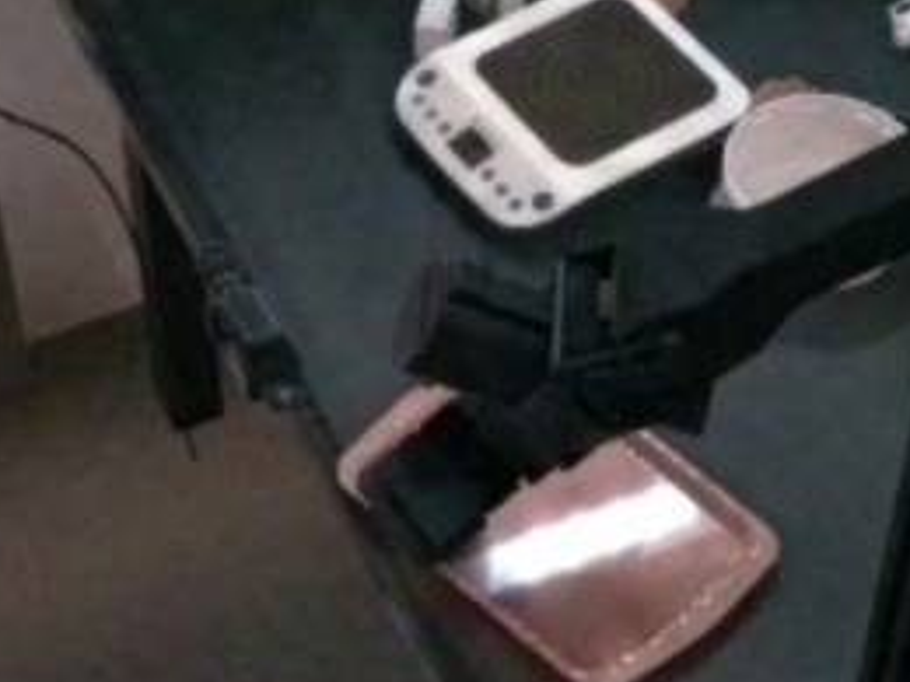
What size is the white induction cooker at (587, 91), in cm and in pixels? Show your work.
Real size: about 18.4 cm
Edge pixels: (438, 169), (692, 38)
Size in pixels = sqrt((692 - 438)^2 + (169 - 38)^2) = 286 px
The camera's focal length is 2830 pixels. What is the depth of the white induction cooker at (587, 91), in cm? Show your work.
Depth = focal length * real size / size in pixels = 2830 * 18.4 / 286 = 182.1 cm
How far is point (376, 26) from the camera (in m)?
1.840
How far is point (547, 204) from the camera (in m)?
1.690
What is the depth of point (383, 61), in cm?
182.0
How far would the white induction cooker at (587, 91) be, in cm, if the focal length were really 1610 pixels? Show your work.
Depth = focal length * real size / size in pixels = 1610 * 18.4 / 286 = 103.6 cm
